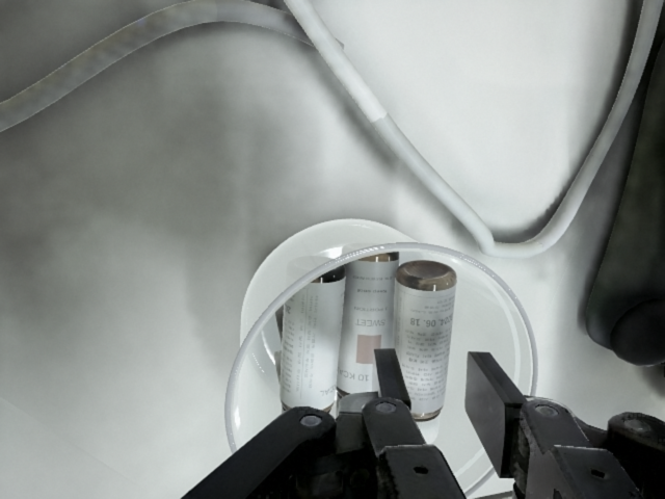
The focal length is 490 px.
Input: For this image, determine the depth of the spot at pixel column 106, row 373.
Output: Estimated at 0.226 m.
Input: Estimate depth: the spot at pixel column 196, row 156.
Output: Around 0.207 m.
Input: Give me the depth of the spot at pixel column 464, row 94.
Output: 0.222 m or so.
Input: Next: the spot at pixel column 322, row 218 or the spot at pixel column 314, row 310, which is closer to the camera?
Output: The spot at pixel column 314, row 310, I think.
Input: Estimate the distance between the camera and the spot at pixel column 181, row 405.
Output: Maybe 0.238 m.
